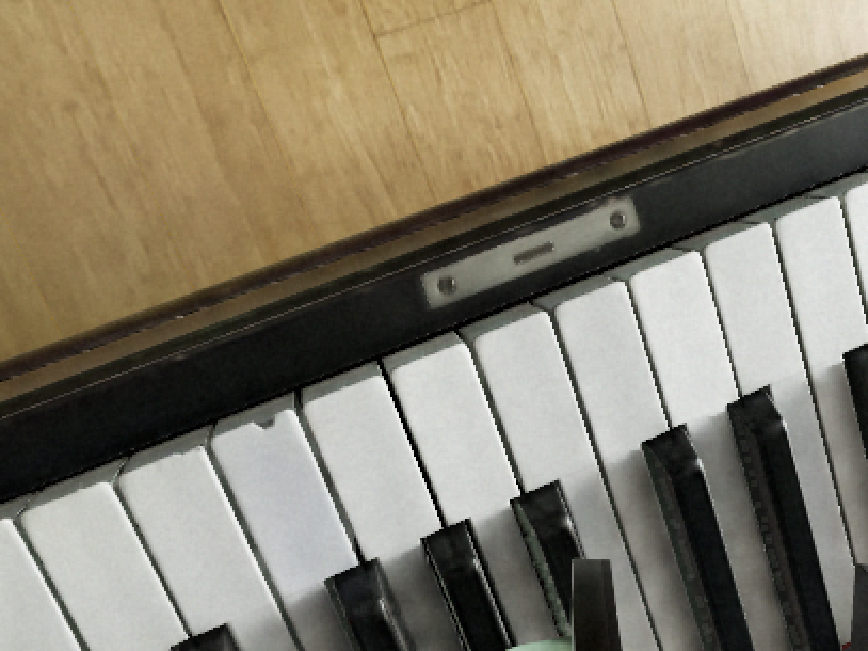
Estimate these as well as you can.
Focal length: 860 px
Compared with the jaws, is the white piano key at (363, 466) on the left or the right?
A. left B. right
A
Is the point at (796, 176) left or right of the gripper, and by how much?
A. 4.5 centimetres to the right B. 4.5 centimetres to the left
A
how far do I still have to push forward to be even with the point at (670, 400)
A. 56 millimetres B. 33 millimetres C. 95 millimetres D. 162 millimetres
C
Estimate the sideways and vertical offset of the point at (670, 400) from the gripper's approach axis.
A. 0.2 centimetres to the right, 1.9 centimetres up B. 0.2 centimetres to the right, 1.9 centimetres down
A
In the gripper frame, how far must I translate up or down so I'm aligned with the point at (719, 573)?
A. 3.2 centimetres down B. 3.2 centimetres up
A
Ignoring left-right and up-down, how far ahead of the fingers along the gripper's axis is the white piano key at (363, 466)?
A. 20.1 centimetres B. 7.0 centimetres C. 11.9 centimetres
B
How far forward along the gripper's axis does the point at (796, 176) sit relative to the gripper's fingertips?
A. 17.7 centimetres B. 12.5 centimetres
B
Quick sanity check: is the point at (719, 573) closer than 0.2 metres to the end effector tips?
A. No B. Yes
B
